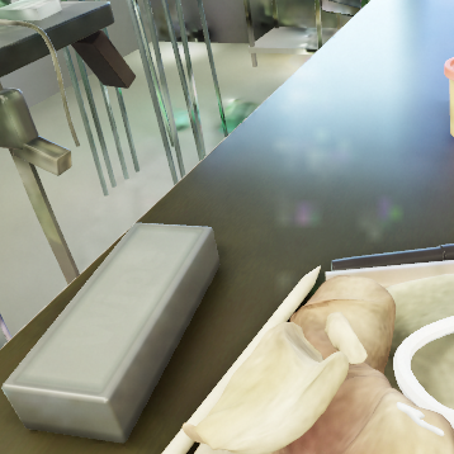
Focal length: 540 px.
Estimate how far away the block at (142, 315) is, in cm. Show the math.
Real span ≈ 13.1 cm
Edges: (48, 432), (212, 230)
Span in the image = √((212 − 48)² + (432 − 230)²) = 260 px
Depth = focal length × real span / span in the image = 540 × 13.1 / 260 = 27.2 cm
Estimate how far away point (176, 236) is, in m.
0.316
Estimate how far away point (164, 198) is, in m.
0.413
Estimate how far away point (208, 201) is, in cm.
40.5
